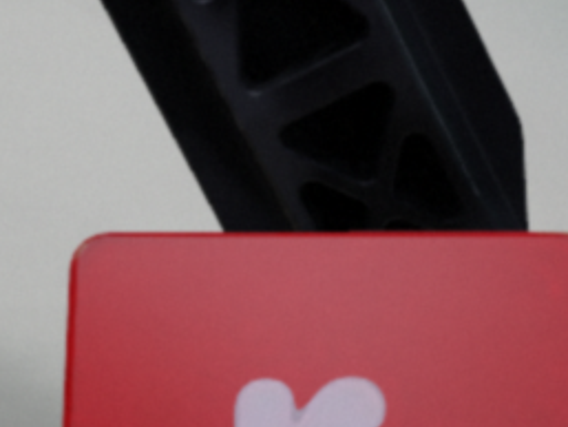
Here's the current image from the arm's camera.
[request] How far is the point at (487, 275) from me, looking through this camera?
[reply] 9.6 centimetres.
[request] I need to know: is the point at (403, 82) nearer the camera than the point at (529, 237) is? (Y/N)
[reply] N.
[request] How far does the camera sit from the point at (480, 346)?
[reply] 9.4 centimetres.
